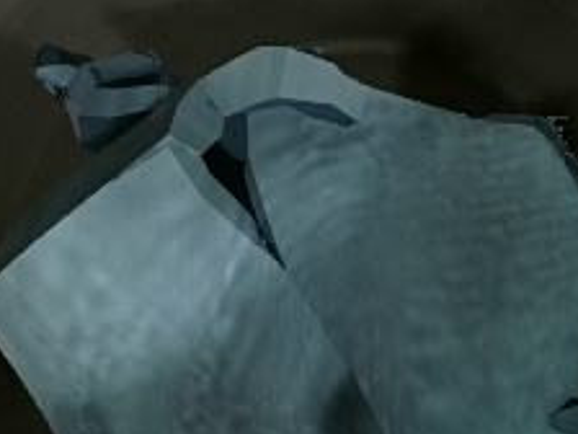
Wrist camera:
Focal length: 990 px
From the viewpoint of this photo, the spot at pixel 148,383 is 109 mm away.
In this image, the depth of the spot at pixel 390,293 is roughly 104 mm.
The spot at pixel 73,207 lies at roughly 103 mm from the camera.
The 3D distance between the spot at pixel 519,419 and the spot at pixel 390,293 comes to 18 mm.
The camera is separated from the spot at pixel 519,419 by 102 mm.
